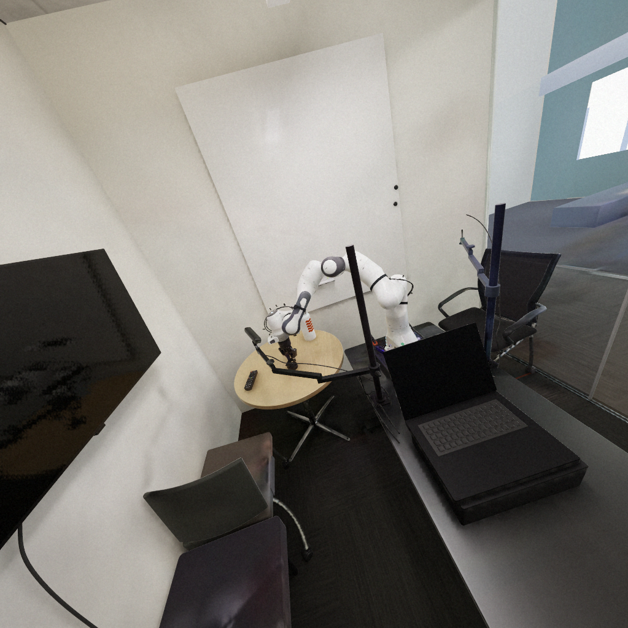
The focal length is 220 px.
Looking at this photo, is the spot at (x=111, y=161) or the laptop computer located at (x=440, y=369) farther from where the picture was taken?
[a] the laptop computer located at (x=440, y=369)
[b] the spot at (x=111, y=161)
Answer: b
Looking at this photo, is the spot at (x=196, y=213) or the spot at (x=51, y=422) farther from where the picture was taken?
[a] the spot at (x=51, y=422)
[b] the spot at (x=196, y=213)
Answer: b
Looking at this photo, is the spot at (x=314, y=102) or the spot at (x=180, y=322) farther from where the picture was taken?
[a] the spot at (x=314, y=102)
[b] the spot at (x=180, y=322)
Answer: b
Camera-to-spot at (x=201, y=46) range?
[a] 1.83 m
[b] 1.16 m
Answer: b
From the camera, how far is the spot at (x=220, y=234)?
[a] 1.51 m
[b] 11.81 m
[c] 3.00 m
[d] 5.95 m
Answer: a
Calculate the distance from the laptop computer located at (x=440, y=369) to the spot at (x=111, y=161).
[a] 0.77 m
[b] 1.24 m
[c] 1.99 m
Answer: c
